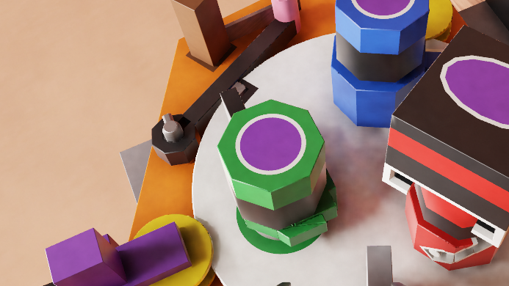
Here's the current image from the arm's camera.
narrower than 1.8 cm, the green black octagonal cylinder at 289,189? Return a boolean.
false

The purple branching block — depth, in centimetres?
24.7 cm

Tell me how far it is between the purple branching block at 98,273 and the green black octagonal cylinder at 289,189. [centimetres]
7.6 cm

Determine the distance from the black box at 463,132 to the blue cylinder at 396,17. [centimetres]
6.9 cm

Is the black box farther from the camera than the blue cylinder at 396,17, or is it the other way around?
the blue cylinder

